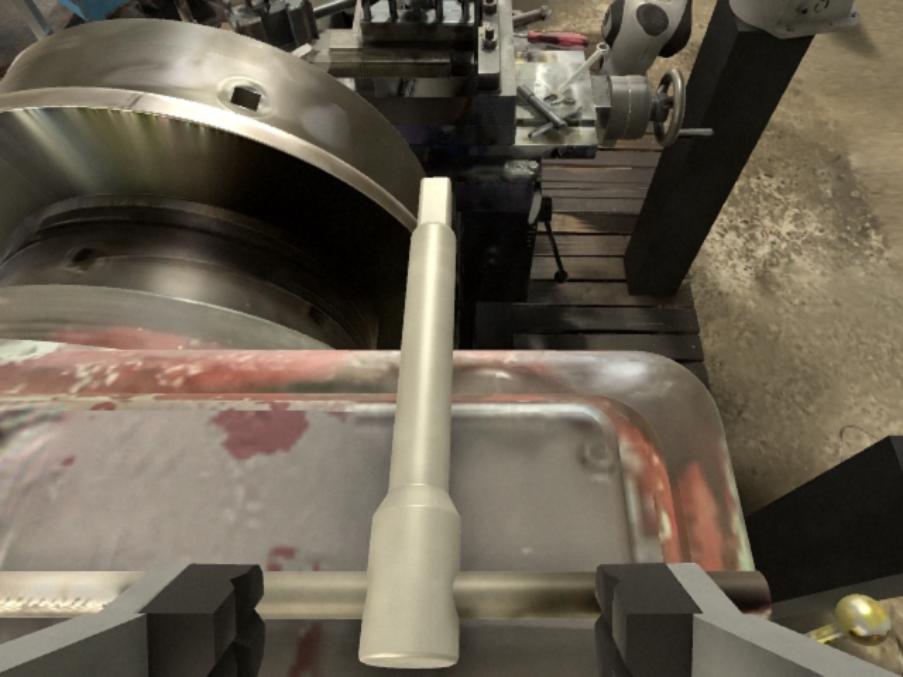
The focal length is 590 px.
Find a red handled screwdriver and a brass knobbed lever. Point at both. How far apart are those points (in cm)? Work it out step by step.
Red handled screwdriver: at (566, 37), depth ≈ 100.6 cm
Brass knobbed lever: at (855, 625), depth ≈ 32.3 cm
Offset across the image ≈ 67.7 cm
Depth offset = 100.6 − 32.3 = 68.3 cm
Distance = √(offset across the image² + depth offset²) = √(67.7² + 68.3²) = 96.2 cm
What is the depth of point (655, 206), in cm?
152.2
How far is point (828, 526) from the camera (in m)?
0.782
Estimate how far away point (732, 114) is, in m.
1.204
